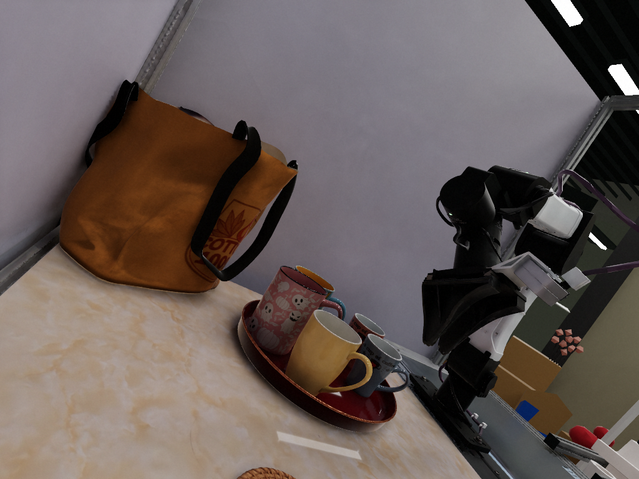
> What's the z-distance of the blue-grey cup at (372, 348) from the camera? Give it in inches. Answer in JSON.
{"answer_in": 23.3}
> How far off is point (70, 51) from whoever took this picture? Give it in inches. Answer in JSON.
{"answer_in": 12.9}
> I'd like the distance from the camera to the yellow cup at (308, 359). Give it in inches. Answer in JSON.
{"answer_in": 19.2}
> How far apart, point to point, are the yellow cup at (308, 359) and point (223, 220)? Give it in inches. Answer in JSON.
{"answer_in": 9.7}
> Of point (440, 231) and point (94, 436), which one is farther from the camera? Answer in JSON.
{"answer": "point (440, 231)"}
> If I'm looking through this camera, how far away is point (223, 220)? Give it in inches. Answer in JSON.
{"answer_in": 22.1}
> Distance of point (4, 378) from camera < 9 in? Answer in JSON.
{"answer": false}
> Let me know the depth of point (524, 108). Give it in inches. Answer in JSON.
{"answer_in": 38.8}
